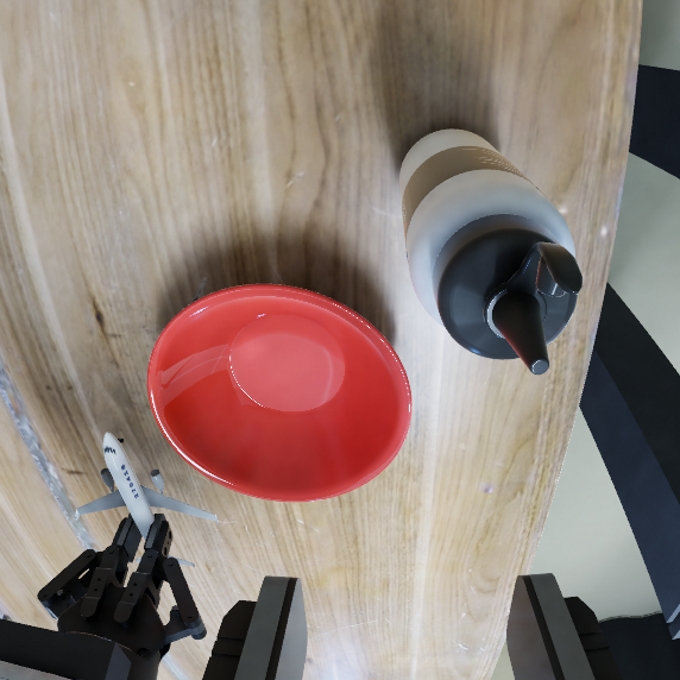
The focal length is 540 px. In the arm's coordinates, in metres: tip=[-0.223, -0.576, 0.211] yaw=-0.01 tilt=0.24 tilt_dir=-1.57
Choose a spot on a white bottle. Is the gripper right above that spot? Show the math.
White bottle: at (439, 196)
Where the gripper would land: (392, 218)
Gap right in the picture ≈ 0.015 m
Gap up in the picture ≈ 0.048 m
Picture right, in the arm's axes = (cos(yaw), sin(yaw)) = (cos(-0.01), sin(-0.01)) = (1.000, -0.010)
Picture up, in the arm's axes = (-sin(yaw), cos(yaw)) = (0.010, 1.000)
Move = gap right × picture right + gap up × picture up = 0.015 × (1.000, -0.010) + 0.048 × (0.010, 1.000) = (0.015, 0.048) m
Goal = tip + move = (-0.223, -0.576) + (0.015, 0.048) = (-0.208, -0.528) m
Distance to move = √(0.015² + 0.048²) = 0.050 m
Lined up (within 0.02 m)? 0.050 ≥ 0.02, so no
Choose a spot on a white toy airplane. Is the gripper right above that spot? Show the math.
White toy airplane: at (112, 448)
Where the gripper would land: (392, 218)
Gap right in the picture ≈ -0.188 m
Gap up in the picture ≈ -0.128 m
Picture right, in the arm's axes = (cos(yaw), sin(yaw)) = (cos(-0.01), sin(-0.01)) = (1.000, -0.010)
Picture up, in the arm's axes = (-sin(yaw), cos(yaw)) = (0.010, 1.000)
Move = gap right × picture right + gap up × picture up = -0.188 × (1.000, -0.010) + (-0.128) × (0.010, 1.000) = (-0.189, -0.126) m
Goal = tip + move = (-0.223, -0.576) + (-0.189, -0.126) = (-0.412, -0.702) m
Distance to move = √((-0.189)² + (-0.126)²) = 0.227 m
Lined up (within 0.02 m)? 0.227 ≥ 0.02, so no
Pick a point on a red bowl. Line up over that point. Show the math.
Red bowl: at (260, 416)
Where the gripper would land: (392, 218)
Gap right in the picture ≈ -0.093 m
Gap up in the picture ≈ -0.140 m
Picture right, in the arm's axes = (cos(yaw), sin(yaw)) = (cos(-0.01), sin(-0.01)) = (1.000, -0.010)
Picture up, in the arm's axes = (-sin(yaw), cos(yaw)) = (0.010, 1.000)
Move = gap right × picture right + gap up × picture up = -0.093 × (1.000, -0.010) + (-0.140) × (0.010, 1.000) = (-0.094, -0.139) m
Goal = tip + move = (-0.223, -0.576) + (-0.094, -0.139) = (-0.317, -0.715) m
Distance to move = √((-0.094)² + (-0.139)²) = 0.168 m
Lined up before the move (within 0.02 m)? 0.168 ≥ 0.02, so no
